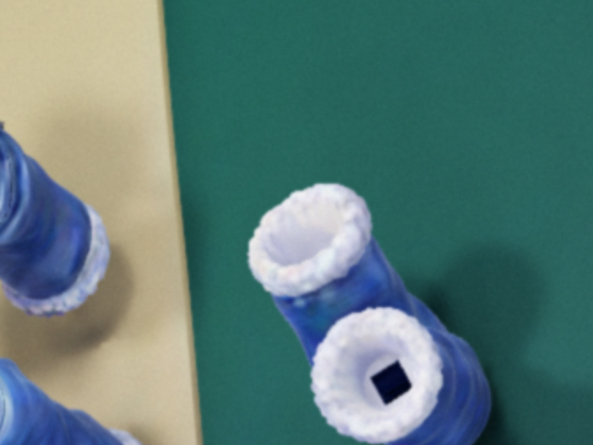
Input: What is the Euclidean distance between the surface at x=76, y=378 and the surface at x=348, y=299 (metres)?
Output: 0.29
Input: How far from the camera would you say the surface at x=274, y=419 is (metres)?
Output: 2.89
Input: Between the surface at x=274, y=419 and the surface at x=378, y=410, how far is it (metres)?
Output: 0.19
